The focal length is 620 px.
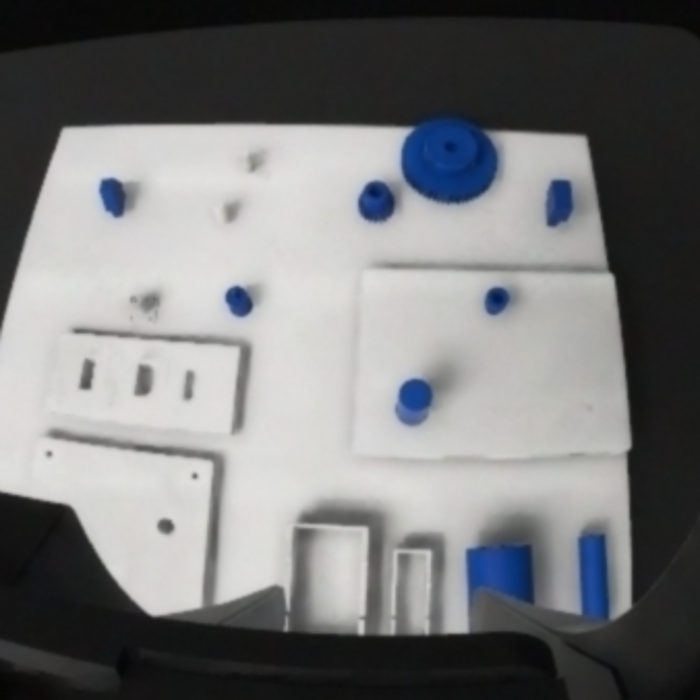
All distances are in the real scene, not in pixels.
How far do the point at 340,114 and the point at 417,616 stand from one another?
323mm

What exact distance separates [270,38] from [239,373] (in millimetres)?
269

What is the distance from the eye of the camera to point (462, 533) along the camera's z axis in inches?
12.50

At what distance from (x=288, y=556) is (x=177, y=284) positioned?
0.571ft

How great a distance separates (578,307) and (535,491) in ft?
0.35

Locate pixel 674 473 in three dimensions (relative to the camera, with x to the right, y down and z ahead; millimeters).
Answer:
(185, 79, 325)

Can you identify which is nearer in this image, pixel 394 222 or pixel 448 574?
pixel 448 574

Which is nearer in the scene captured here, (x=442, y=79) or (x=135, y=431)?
(x=135, y=431)

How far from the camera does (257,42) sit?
0.43 m

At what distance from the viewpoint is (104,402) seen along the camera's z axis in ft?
1.11

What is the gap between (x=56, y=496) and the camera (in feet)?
1.06

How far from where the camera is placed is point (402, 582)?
31.1cm

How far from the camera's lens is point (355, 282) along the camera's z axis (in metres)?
0.36

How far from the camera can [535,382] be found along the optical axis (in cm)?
32.6

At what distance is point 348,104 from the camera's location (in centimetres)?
41.1

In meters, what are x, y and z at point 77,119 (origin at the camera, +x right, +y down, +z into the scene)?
(-0.212, -0.169, 0.420)

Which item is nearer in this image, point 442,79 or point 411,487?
point 411,487
